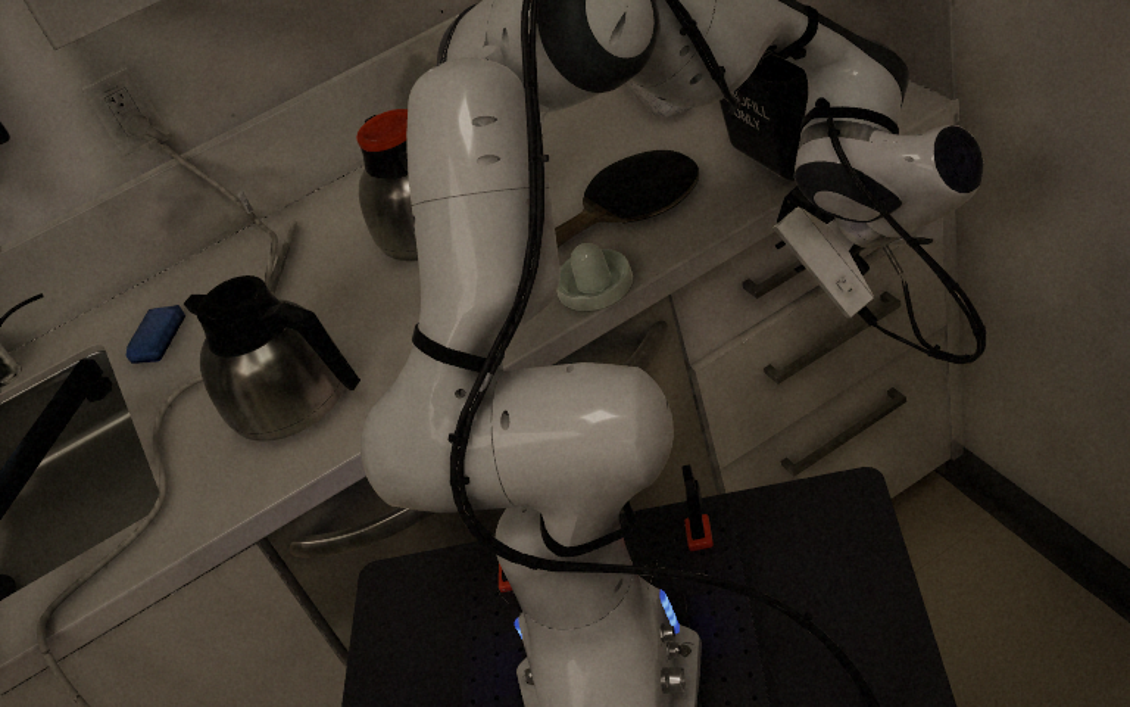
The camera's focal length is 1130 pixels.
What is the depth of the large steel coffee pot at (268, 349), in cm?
143.7
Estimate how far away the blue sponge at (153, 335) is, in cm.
172.9
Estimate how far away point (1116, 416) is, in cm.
163.3
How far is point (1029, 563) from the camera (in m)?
1.997
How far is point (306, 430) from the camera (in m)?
1.419
